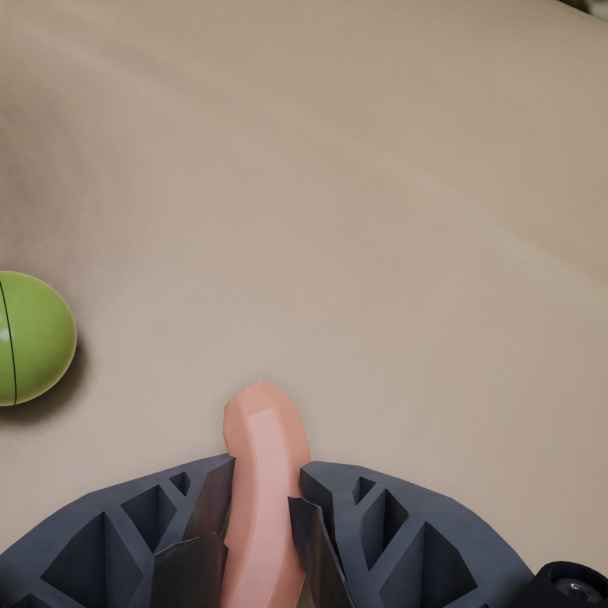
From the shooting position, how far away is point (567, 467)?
0.169m

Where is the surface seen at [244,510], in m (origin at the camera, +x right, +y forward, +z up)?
(-0.012, 0.107, -0.041)

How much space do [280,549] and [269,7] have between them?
230 mm

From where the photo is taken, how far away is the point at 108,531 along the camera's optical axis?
7.8 centimetres

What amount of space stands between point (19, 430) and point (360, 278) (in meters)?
0.113

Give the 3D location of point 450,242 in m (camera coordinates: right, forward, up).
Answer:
(0.054, 0.201, 0.023)

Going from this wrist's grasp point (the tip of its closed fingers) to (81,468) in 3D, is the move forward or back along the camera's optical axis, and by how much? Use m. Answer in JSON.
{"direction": "forward", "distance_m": 0.027}

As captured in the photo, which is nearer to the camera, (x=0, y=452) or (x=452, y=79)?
(x=0, y=452)

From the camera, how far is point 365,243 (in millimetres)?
194

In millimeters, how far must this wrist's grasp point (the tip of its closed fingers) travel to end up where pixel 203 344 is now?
61

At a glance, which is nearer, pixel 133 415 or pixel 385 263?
pixel 133 415

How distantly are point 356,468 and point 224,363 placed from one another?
0.068 m

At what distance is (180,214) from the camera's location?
18.6cm

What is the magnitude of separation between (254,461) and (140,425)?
0.054 metres

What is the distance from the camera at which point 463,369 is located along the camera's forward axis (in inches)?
7.00

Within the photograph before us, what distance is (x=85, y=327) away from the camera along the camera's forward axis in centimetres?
16.2

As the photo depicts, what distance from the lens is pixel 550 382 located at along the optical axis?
7.14 inches

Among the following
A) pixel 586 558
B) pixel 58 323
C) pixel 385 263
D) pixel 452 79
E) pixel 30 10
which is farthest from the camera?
pixel 452 79

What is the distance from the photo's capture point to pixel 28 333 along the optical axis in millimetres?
126

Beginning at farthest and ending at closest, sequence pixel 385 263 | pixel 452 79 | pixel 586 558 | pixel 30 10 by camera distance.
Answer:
pixel 452 79, pixel 30 10, pixel 385 263, pixel 586 558

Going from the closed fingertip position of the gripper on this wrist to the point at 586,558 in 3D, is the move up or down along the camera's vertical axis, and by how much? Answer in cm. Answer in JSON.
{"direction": "down", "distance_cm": 3.3}

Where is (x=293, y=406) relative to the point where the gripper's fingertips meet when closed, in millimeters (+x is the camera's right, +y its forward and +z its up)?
(5, 4, 18)

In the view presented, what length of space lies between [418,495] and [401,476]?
0.071 m

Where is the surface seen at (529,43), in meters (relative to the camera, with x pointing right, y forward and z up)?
(0.111, 0.268, 0.129)

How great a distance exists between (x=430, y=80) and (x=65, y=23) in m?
0.155

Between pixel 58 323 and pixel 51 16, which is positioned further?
pixel 51 16

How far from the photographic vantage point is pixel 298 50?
0.235 meters
